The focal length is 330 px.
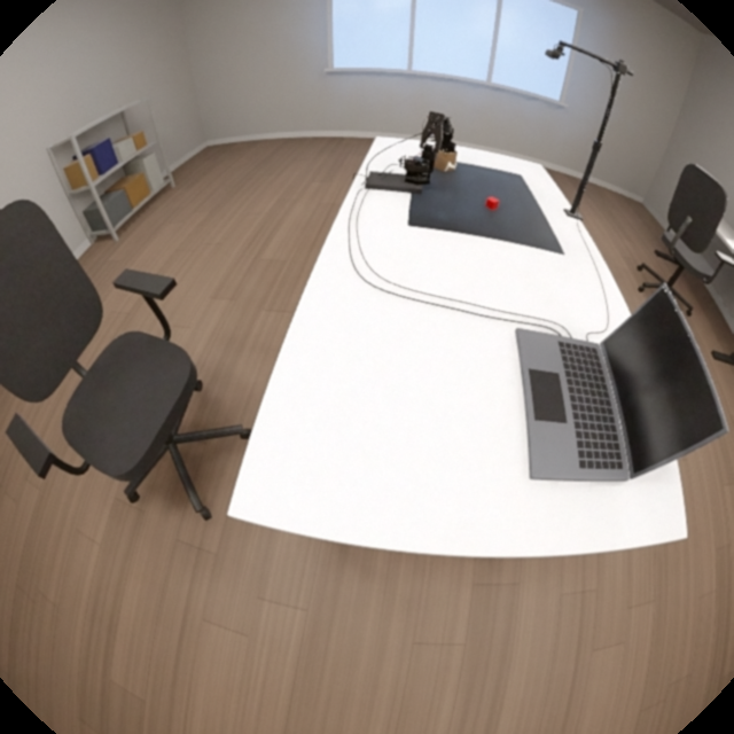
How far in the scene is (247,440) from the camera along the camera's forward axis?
4.181ft

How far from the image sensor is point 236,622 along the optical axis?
0.864 metres

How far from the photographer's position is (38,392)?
66.9 centimetres

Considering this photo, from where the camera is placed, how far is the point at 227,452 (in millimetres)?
1242

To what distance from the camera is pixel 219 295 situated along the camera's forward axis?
1.761 metres

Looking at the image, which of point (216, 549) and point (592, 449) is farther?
point (216, 549)

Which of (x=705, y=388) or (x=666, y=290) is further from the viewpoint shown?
(x=666, y=290)

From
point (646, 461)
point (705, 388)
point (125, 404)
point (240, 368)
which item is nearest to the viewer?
point (705, 388)

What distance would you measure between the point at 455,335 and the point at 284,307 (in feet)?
4.085

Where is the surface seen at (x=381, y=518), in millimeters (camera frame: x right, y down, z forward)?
(21, 219, 444)

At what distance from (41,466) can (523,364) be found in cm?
108.4

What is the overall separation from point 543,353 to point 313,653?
115.3cm

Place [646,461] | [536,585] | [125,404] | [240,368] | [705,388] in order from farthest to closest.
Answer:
[240,368] → [536,585] → [125,404] → [646,461] → [705,388]

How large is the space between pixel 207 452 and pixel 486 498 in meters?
1.160

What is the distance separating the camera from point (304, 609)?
914mm

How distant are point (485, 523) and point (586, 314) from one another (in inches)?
22.71

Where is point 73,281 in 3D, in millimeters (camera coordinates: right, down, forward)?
(-935, -273, 740)

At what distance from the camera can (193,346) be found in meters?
1.547

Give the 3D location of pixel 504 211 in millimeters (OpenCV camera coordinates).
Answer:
(455, -516, 953)

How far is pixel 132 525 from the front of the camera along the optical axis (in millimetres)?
1023

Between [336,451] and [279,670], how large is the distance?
3.221 ft

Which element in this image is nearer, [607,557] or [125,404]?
[125,404]

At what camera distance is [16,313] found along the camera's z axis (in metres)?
0.562
